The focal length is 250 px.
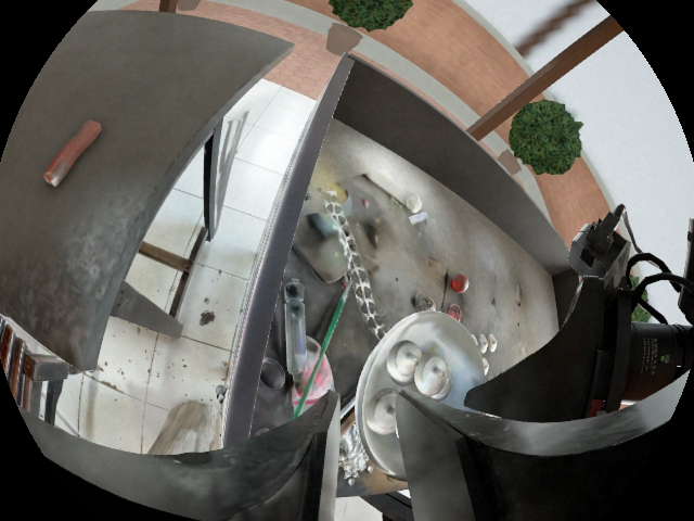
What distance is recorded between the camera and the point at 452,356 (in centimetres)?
15.8

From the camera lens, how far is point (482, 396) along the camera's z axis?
13.4 centimetres

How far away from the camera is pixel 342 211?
28.0 cm

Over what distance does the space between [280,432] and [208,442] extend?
2.182 ft

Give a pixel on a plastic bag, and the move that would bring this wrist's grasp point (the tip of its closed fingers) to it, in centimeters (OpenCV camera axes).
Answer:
[312,348], offset (-3.8, 2.8, 12.1)

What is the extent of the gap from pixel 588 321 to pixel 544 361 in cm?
3.8

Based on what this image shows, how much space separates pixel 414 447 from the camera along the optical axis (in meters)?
0.06

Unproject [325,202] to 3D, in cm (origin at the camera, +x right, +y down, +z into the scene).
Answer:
(-2.4, -6.7, 27.9)

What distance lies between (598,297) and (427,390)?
0.414 ft

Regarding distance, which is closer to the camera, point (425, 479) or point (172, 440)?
point (425, 479)

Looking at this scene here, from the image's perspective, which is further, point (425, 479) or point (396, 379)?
point (396, 379)

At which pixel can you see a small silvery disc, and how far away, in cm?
(410, 353), 13.9 cm

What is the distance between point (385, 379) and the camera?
13.3 cm

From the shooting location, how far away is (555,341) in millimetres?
111

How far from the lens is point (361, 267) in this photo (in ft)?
0.85

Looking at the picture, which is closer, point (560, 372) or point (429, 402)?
point (429, 402)

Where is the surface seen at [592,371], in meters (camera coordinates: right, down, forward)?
(0.142, 0.064, 0.082)

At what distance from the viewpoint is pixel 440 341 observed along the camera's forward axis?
157 millimetres

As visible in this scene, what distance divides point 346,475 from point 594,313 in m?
0.25
